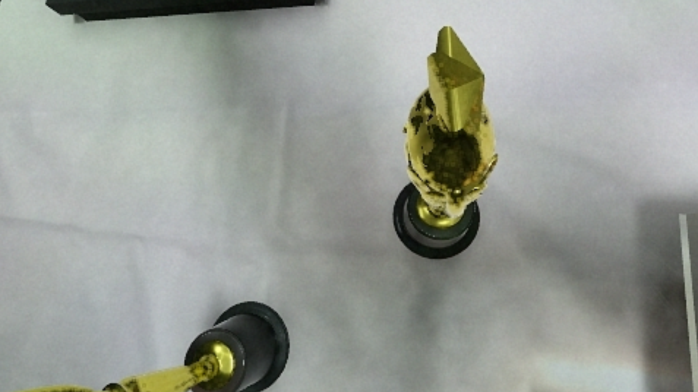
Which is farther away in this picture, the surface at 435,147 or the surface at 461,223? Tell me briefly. The surface at 461,223 is farther.
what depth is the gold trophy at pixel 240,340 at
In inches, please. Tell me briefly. Roughly 6 inches from the viewpoint.
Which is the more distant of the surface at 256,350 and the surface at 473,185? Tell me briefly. The surface at 256,350, I'd say.
